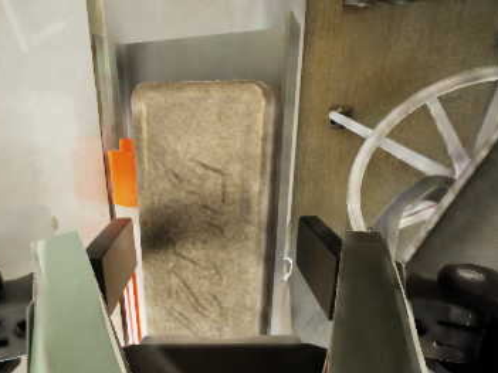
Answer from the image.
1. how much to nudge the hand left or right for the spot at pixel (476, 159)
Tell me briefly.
My estimate is 19 cm right.
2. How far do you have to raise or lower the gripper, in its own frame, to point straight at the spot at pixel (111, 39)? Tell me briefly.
About 8 cm up.
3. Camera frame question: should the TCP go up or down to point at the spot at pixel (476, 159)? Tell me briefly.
I'd say up.
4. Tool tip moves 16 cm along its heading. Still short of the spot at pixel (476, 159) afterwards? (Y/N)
N
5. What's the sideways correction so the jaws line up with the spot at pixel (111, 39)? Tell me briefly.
That's 5 cm left.
